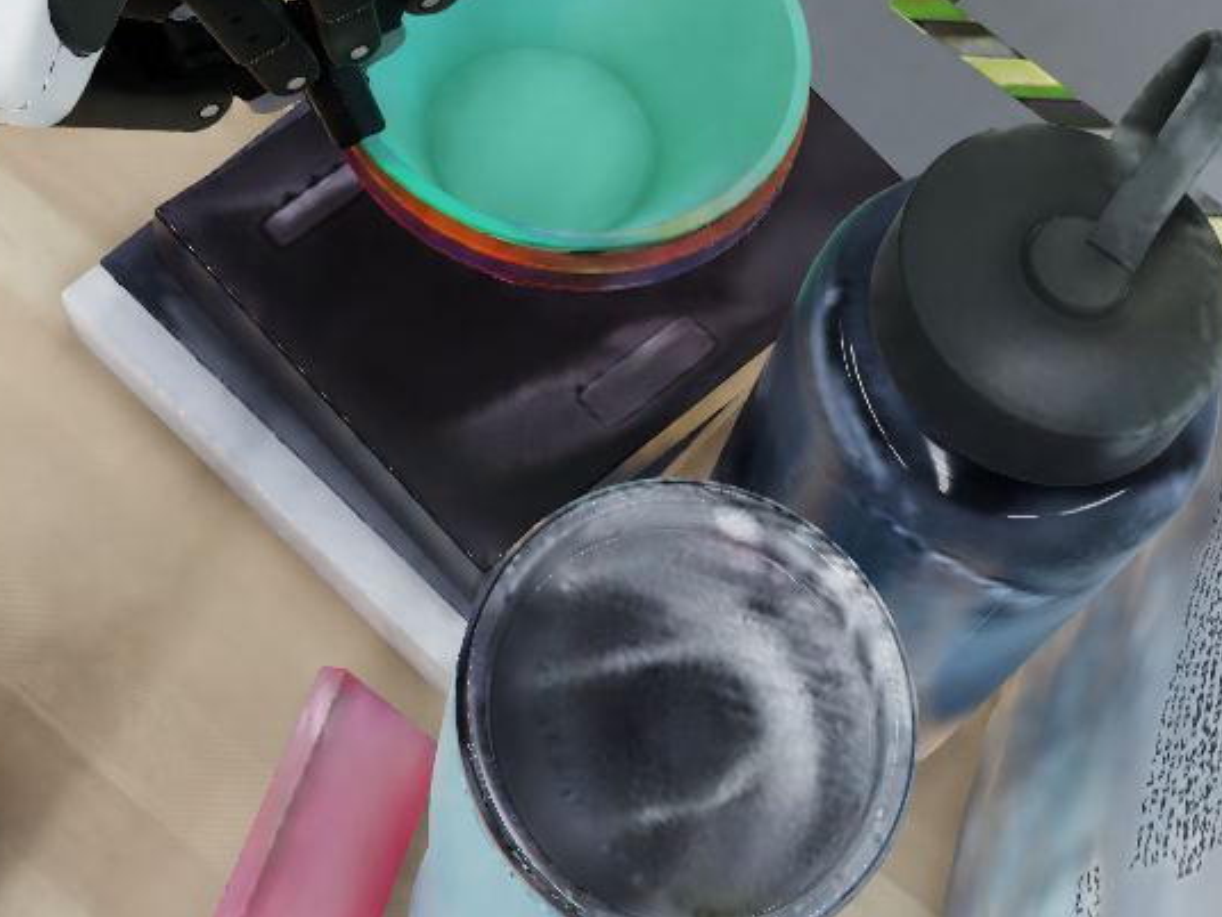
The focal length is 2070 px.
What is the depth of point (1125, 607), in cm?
49.5
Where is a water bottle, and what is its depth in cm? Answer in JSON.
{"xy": [1081, 347], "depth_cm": 39.2}
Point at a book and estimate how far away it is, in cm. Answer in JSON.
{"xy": [338, 525], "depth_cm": 53.7}
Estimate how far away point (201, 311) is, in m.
0.555
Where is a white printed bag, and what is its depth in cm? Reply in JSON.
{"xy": [1186, 840], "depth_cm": 39.8}
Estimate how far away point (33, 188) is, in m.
0.581
